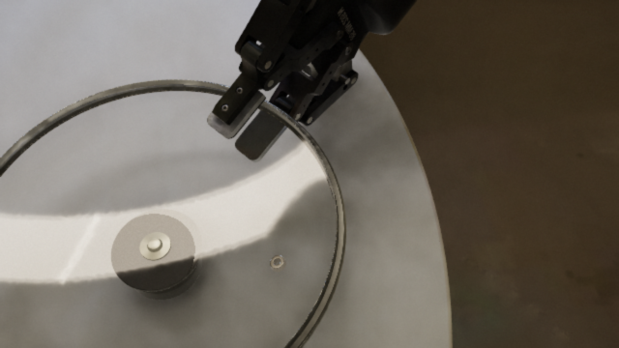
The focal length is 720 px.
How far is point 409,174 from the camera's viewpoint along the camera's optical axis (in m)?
0.523

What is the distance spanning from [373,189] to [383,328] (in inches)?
4.13

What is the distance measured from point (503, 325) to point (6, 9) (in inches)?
36.25

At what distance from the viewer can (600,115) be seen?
1.444m

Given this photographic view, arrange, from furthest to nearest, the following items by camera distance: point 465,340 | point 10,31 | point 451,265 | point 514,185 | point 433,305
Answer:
point 514,185
point 451,265
point 465,340
point 10,31
point 433,305

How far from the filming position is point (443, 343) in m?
0.451

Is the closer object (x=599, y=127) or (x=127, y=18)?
(x=127, y=18)

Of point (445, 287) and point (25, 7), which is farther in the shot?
point (25, 7)

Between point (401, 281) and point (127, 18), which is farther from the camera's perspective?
point (127, 18)

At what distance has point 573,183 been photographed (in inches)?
53.53

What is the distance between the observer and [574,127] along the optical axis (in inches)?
56.38

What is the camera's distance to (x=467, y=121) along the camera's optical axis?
1.455 meters

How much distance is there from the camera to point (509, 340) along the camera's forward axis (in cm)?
119.6

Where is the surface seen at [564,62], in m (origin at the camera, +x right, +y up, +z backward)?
(0.544, 0.239, -1.528)

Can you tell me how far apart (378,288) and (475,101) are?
42.29 inches

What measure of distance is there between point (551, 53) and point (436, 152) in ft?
1.211

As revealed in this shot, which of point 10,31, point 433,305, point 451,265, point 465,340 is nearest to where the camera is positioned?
point 433,305

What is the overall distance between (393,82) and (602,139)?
0.433 metres

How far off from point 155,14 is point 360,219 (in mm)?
275

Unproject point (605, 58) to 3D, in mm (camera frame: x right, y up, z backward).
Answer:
(633, 247, -1527)

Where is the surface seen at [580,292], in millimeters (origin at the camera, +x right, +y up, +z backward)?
(469, -205, -1237)

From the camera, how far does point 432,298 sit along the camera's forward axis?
1.537ft

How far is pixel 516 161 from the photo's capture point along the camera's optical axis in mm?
1394
